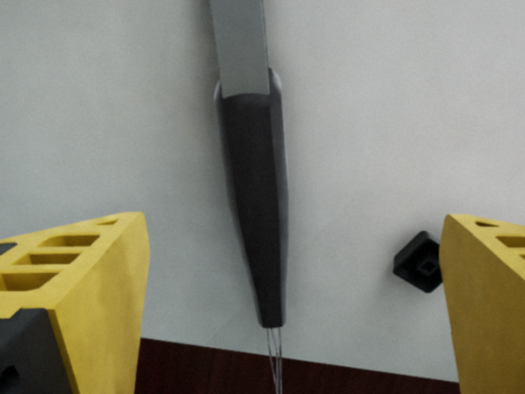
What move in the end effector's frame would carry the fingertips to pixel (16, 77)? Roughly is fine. Left by 0.08 meters; up by 0.03 meters; forward by 0.04 meters.
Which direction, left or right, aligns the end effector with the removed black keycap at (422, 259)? Right.
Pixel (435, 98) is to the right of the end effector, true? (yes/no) Yes.
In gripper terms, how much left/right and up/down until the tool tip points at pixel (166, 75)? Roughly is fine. Left by 0.04 meters; up by 0.03 meters.
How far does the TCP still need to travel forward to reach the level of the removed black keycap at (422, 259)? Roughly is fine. 0.03 meters.
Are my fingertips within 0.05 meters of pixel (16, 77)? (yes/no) No.
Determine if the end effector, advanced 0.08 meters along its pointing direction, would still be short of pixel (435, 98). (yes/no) No.
